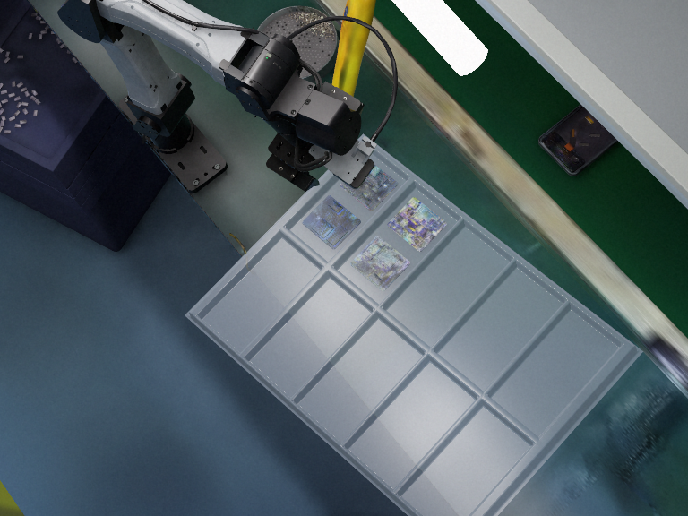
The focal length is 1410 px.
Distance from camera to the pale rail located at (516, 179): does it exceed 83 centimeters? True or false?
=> true
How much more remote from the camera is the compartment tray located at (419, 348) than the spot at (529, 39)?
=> 39 centimeters
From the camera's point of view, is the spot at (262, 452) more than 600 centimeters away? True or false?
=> false
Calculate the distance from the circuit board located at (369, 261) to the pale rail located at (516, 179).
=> 24 centimeters
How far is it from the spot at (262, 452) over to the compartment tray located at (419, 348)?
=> 93 centimeters
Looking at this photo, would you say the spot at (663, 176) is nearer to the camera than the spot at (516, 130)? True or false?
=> true
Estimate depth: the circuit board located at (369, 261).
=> 198 centimeters
